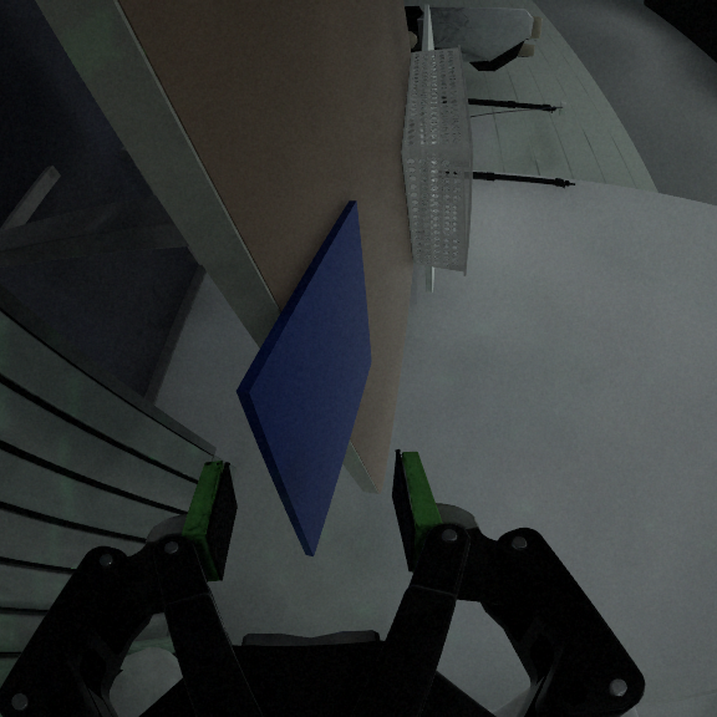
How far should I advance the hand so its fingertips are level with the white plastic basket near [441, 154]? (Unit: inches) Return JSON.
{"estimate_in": 11.7}
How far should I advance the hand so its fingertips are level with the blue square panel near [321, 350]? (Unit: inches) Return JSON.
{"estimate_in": 1.3}
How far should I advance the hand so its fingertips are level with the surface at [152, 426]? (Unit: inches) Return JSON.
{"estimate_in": 4.7}
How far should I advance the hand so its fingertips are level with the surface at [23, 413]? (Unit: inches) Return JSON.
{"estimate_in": 1.2}
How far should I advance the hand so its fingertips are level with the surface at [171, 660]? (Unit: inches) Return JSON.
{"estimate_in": 0.6}
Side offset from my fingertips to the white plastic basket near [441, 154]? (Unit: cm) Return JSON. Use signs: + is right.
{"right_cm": 12.9}
